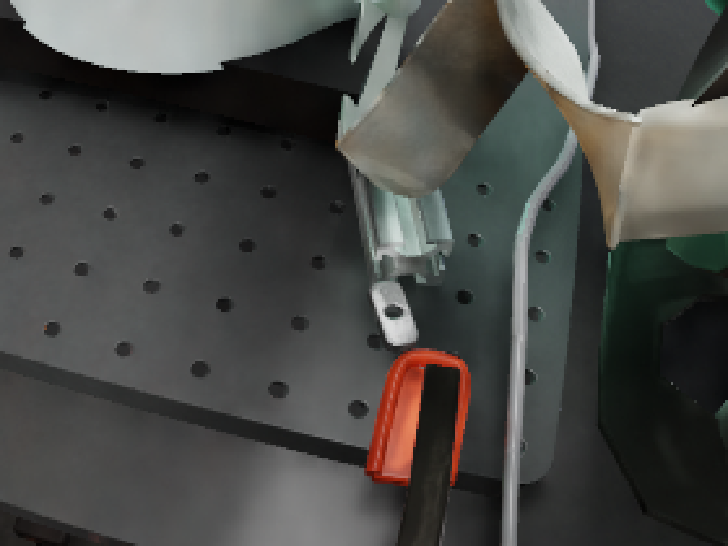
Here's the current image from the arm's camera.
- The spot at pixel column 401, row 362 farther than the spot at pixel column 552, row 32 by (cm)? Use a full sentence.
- Measured from the camera, the spot at pixel column 401, row 362 sits behind the spot at pixel column 552, row 32 by 7.0 centimetres.
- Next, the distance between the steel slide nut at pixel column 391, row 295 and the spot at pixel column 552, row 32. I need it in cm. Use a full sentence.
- The spot at pixel column 552, row 32 lies at a distance from the steel slide nut at pixel column 391, row 295 of about 11.6 centimetres.
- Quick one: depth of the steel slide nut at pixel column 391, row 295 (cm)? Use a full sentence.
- The depth at the steel slide nut at pixel column 391, row 295 is 28.2 centimetres.
